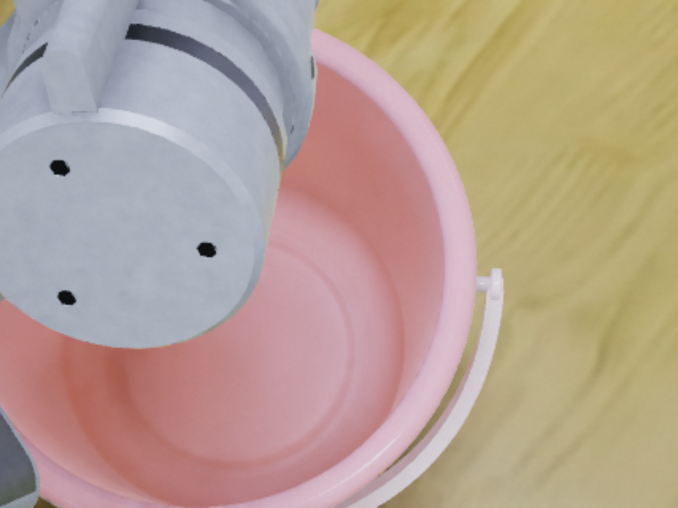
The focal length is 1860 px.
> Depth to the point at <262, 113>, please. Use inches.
About 16.1 inches
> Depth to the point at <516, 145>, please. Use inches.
About 35.6 inches
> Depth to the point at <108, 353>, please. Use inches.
About 34.6 inches
